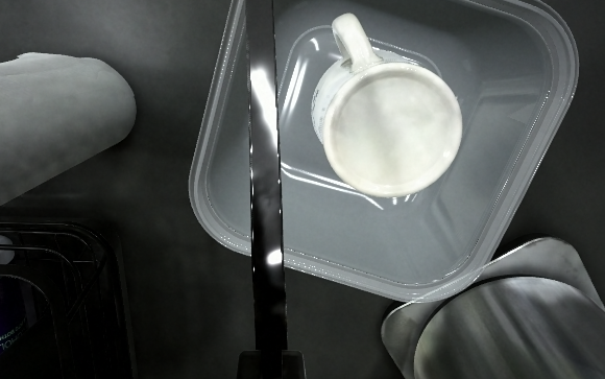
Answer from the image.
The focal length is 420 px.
Estimate depth: the white cup at (412, 120). Roughly is fine.

Its depth is about 0.22 m.

If I'm looking through this camera, how far away is the glossy black utensil at (261, 265)? Roughly is fine.

I'd say 0.13 m.

Which lies at the greater depth: point (126, 191) or the black rack at (30, 278)?

Farther: point (126, 191)

Estimate the distance that separates the glossy black utensil at (261, 265) and the black rack at (30, 278). Roughly is fine.

Estimated: 0.16 m.

Distance from point (7, 37) to the white cup at (412, 120)? Roughly is fine.

About 0.29 m.

From this vantage point, how far off is point (154, 119)? Roughly is fine.

About 0.31 m.

What is the distance between point (114, 315) and point (388, 175), measured point to point? Roughly is fine.

Around 0.27 m.

